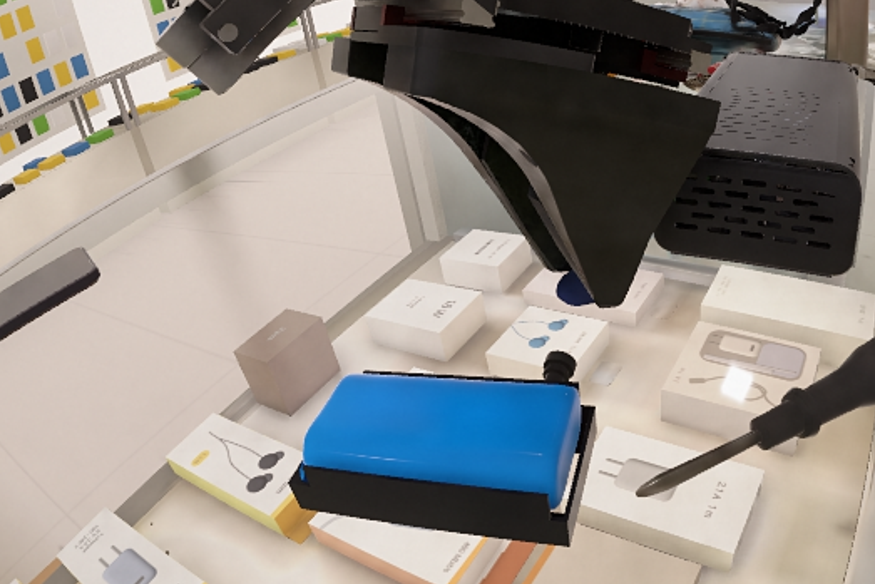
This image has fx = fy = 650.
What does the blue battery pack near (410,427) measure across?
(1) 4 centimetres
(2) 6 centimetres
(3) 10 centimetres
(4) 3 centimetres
1
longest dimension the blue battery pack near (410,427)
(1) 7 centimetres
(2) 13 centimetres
1
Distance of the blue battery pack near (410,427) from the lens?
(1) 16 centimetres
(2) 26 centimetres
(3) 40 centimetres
1
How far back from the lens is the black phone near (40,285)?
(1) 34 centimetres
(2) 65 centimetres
1
